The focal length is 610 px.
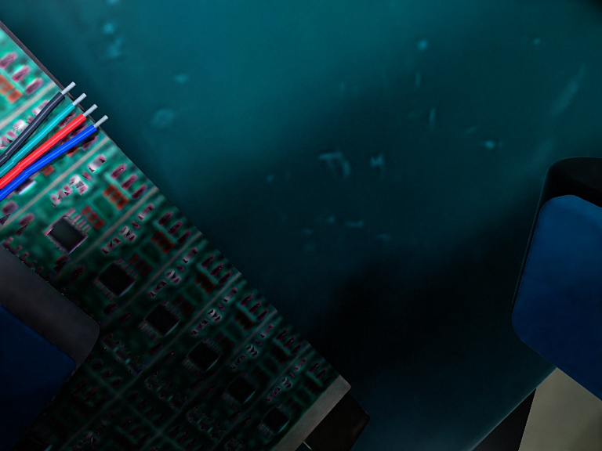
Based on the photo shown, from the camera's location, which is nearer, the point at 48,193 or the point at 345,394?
the point at 48,193

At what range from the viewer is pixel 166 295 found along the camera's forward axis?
0.114m

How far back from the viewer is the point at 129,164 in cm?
10.6

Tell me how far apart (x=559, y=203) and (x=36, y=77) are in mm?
80

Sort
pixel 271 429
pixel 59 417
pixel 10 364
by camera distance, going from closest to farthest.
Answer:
pixel 10 364 → pixel 59 417 → pixel 271 429

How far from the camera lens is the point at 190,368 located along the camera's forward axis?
0.119 m

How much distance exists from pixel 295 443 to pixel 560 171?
8.6 centimetres

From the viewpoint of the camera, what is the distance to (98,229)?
0.106 meters

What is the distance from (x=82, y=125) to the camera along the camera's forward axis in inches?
3.98

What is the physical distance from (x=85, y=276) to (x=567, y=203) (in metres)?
0.078

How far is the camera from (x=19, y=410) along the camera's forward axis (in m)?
0.087

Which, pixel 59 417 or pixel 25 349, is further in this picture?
pixel 59 417

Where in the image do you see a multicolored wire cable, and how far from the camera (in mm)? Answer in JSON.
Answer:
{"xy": [5, 187], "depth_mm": 97}

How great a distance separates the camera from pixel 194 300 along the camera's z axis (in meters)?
0.117

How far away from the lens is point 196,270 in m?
0.116

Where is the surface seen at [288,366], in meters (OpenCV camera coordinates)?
(-0.003, 0.030, 0.130)

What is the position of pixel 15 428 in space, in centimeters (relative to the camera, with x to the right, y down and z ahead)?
(-4.1, 2.9, 8.7)
